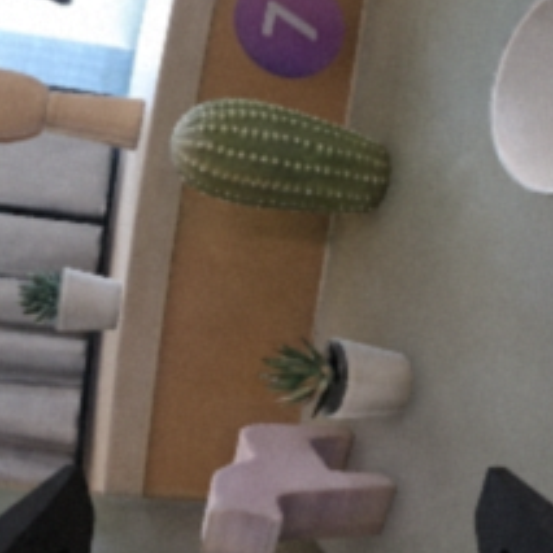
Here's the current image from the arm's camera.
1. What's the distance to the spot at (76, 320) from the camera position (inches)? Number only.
22.7
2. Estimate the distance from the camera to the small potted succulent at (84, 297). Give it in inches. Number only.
22.6
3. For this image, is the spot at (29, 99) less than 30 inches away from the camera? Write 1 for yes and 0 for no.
1
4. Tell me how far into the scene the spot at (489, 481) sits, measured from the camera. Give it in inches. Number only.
4.0
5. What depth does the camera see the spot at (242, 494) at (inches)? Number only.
15.9
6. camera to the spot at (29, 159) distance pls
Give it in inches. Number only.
33.1
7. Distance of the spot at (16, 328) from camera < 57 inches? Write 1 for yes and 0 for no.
1
